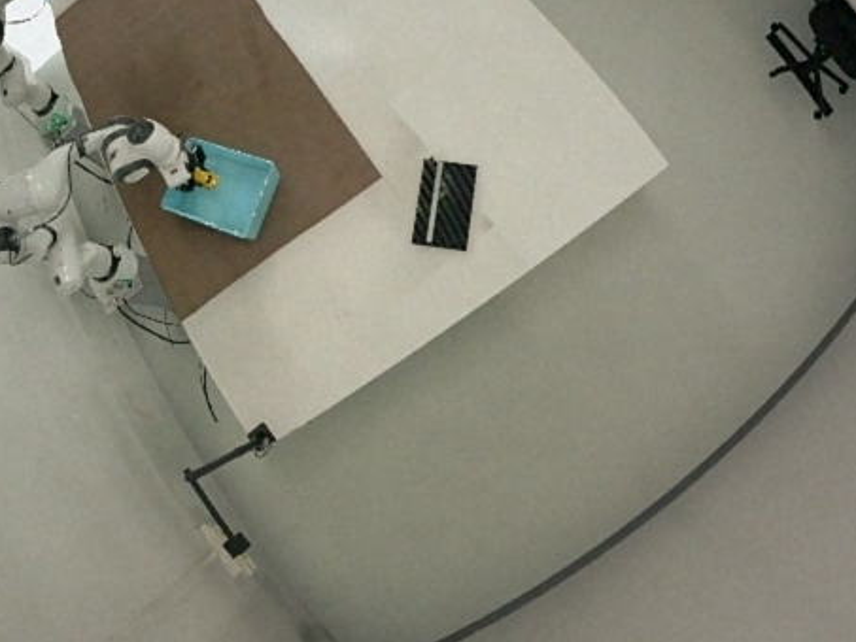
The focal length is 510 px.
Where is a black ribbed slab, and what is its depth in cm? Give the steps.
Pixel: (456, 184)
Opposite edges: (438, 247), (450, 162)
Size in pixels = √((450 - 438)² + (247 - 162)²) = 86 px
Actual size ≈ 25.7 cm
Distance from the camera = focal length · actual size / size in pixels = 510 · 25.7 / 86 = 152.4 cm
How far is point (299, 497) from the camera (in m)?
2.081
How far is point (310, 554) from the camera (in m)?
2.033
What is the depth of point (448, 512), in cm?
203.7
